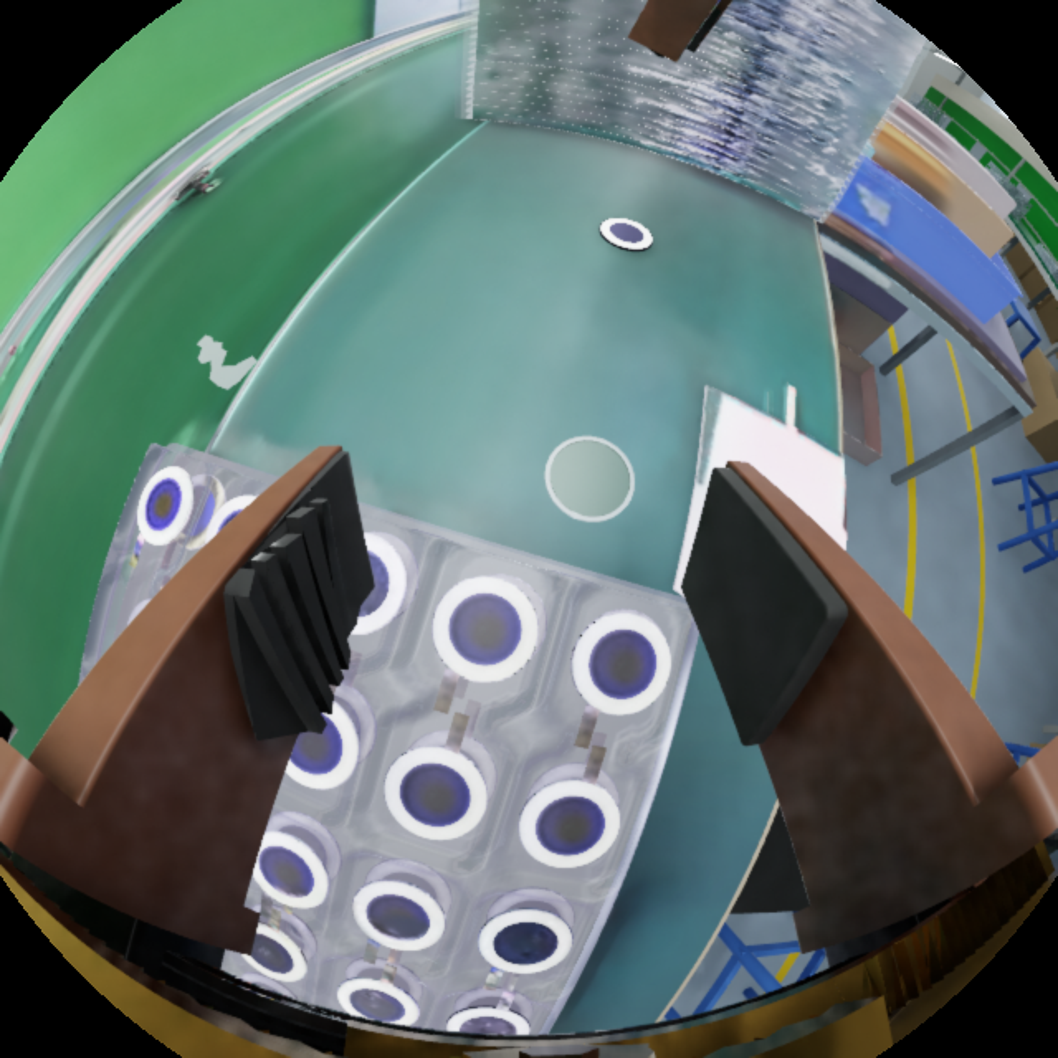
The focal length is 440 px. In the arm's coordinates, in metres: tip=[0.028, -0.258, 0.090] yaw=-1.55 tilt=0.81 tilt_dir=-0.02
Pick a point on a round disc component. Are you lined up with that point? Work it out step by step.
Round disc component: at (622, 681)
Where the gripper would land if lowered straight down: (513, 594)
Offset right in the image ≈ 0.044 m
Offset up in the image ≈ -0.035 m
Image right, in the arm's axes = (cos(yaw), sin(yaw)) = (cos(-1.55), sin(-1.55)) = (0.021, -1.000)
Image up, in the arm's axes = (-sin(yaw), cos(yaw)) = (1.000, 0.021)
Move = offset right × image right + offset up × image up = 0.044 × (0.021, -1.000) + (-0.035) × (1.000, 0.021) = (-0.034, -0.045) m
New position = tip + move = (0.028, -0.258) + (-0.034, -0.045) = (-0.006, -0.303) m
Length of the move = √((-0.034)² + (-0.045)²) = 0.056 m
Lined up (within 0.02 m)? 0.056 ≥ 0.02, so no
